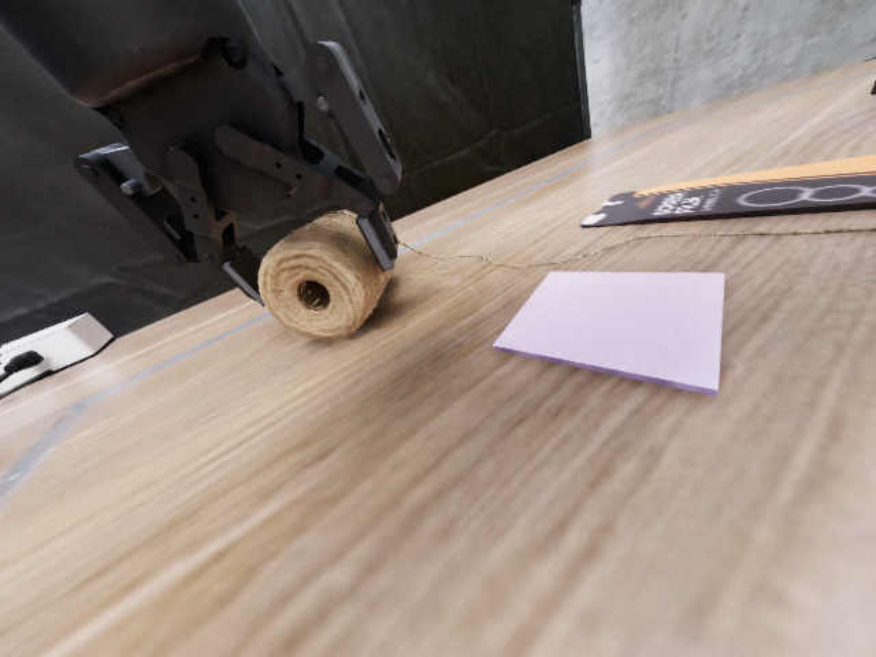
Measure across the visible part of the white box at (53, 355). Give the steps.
True size ≈ 5.5 cm
Opposite edges: (44, 330), (60, 371)
Size in pixels = √((60 - 44)² + (371 - 330)²) = 44 px
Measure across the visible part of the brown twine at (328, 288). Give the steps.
True size ≈ 6.8 cm
Opposite edges: (290, 234), (356, 329)
Size in pixels = √((356 - 290)² + (329 - 234)²) = 116 px
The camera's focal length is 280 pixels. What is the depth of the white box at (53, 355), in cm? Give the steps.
Depth = focal length · true size / size in pixels = 280 · 5.5 / 44 = 35.0 cm
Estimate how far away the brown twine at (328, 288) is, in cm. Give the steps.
Depth = focal length · true size / size in pixels = 280 · 6.8 / 116 = 16.4 cm
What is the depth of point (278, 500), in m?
0.099
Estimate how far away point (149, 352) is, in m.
0.313
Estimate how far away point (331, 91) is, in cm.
11.5
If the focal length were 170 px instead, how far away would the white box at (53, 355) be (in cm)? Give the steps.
Depth = focal length · true size / size in pixels = 170 · 5.5 / 44 = 21.2 cm
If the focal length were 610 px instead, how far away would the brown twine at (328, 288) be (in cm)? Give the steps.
Depth = focal length · true size / size in pixels = 610 · 6.8 / 116 = 35.8 cm
